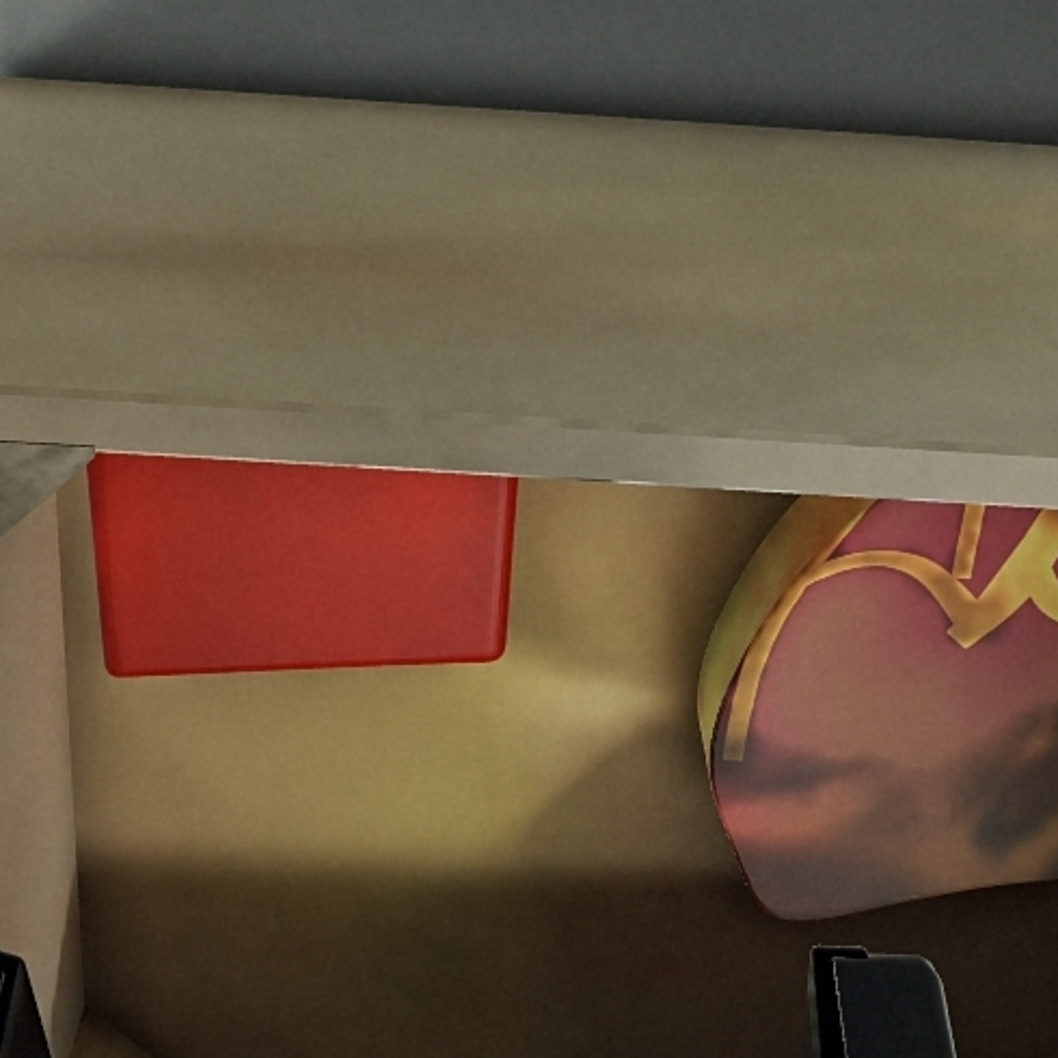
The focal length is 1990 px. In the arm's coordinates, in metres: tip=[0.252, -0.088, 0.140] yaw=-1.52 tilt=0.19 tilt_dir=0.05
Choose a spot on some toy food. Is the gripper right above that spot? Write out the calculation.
Toy food: at (884, 685)
Spot straight below the gripper: (451, 607)
Gap right in the picture: about 0.042 m
Gap up in the picture: about -0.025 m
Picture right, in the arm's axes = (cos(yaw), sin(yaw)) = (cos(-1.52), sin(-1.52)) = (0.051, -0.999)
Picture up, in the arm's axes = (-sin(yaw), cos(yaw)) = (0.999, 0.051)
Move = gap right * picture right + gap up * picture up = 0.042 * (0.051, -0.999) + (-0.025) * (0.999, 0.051) = (-0.023, -0.043) m
Target = tip + move = (0.252, -0.088) + (-0.023, -0.043) = (0.229, -0.131) m
Distance to move = sqrt((-0.023)^2 + (-0.043)^2) = 0.049 m
Lined up (within 0.02 m)? 0.049 >= 0.02, so no
